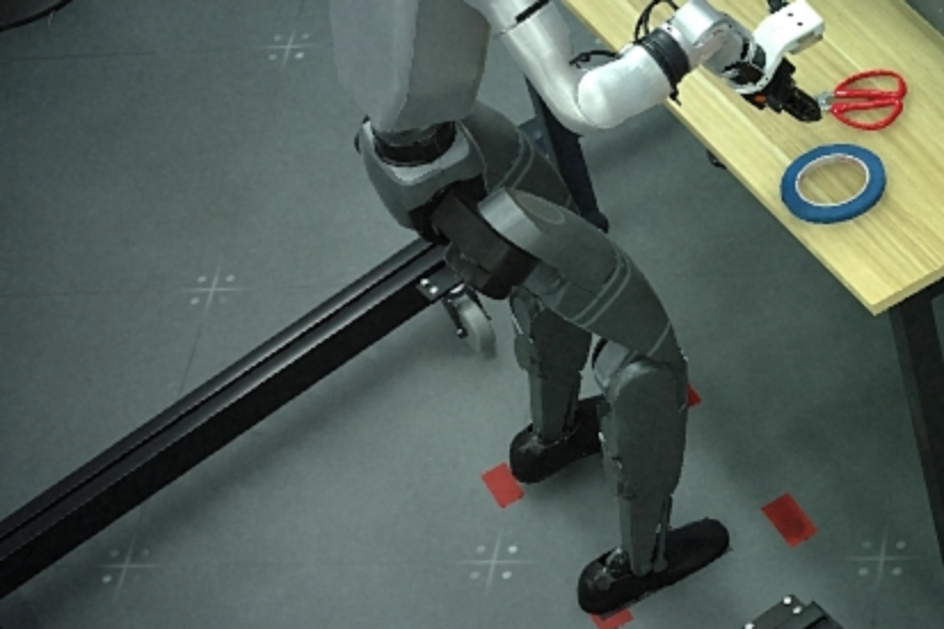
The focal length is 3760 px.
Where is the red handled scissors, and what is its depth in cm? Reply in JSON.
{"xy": [892, 97], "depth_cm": 423.5}
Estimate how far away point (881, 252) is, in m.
4.077
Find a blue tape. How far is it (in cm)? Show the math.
Pixel: (805, 213)
Edges: (780, 184), (886, 184)
Size in the image = 886 - 780 = 106 px
Physical size ≈ 12.0 cm
Distance = focal length * physical size / size in the image = 3760 * 12.0 / 106 = 425.7 cm
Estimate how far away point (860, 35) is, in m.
4.329
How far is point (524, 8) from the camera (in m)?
3.885
